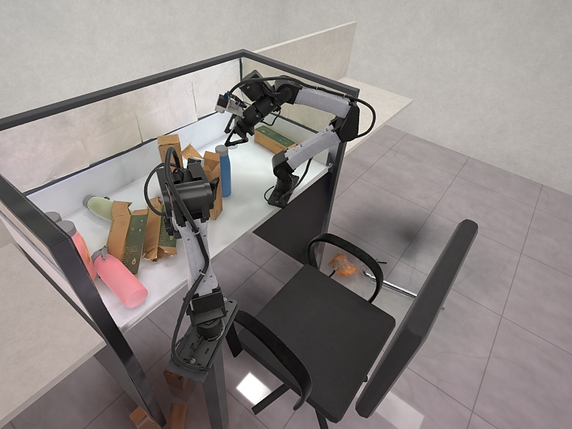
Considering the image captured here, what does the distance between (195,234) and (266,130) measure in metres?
0.950

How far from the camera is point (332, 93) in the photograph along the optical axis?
1.068m

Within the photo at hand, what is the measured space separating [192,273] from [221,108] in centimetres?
55.2

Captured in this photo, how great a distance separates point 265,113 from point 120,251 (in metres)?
0.601

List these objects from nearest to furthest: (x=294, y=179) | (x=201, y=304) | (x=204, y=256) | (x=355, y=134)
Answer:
1. (x=204, y=256)
2. (x=201, y=304)
3. (x=355, y=134)
4. (x=294, y=179)

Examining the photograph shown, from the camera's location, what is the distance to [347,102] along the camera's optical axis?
3.510 ft

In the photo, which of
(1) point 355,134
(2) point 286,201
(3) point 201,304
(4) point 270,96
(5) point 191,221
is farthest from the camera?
(2) point 286,201

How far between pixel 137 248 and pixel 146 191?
0.217m

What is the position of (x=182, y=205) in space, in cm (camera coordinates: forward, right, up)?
(62.8, -19.0, 1.6)

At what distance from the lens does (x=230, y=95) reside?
986 mm

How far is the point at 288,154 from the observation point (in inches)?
47.19

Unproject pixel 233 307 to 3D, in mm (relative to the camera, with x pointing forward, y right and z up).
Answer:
(908, -141, -248)

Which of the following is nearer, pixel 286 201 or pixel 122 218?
pixel 122 218

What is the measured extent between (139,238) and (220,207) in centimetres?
28.4

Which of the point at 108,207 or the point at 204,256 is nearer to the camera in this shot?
the point at 204,256

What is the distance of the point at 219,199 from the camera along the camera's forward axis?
1154mm

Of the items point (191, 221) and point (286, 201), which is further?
point (286, 201)

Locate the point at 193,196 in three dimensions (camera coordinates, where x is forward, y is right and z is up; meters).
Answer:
(0.649, -0.176, 0.035)

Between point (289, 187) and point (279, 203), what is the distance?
7.6 centimetres

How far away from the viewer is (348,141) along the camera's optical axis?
1.142 m

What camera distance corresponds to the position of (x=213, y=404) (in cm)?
113.0

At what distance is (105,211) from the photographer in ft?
3.576

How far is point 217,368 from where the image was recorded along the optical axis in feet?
3.152
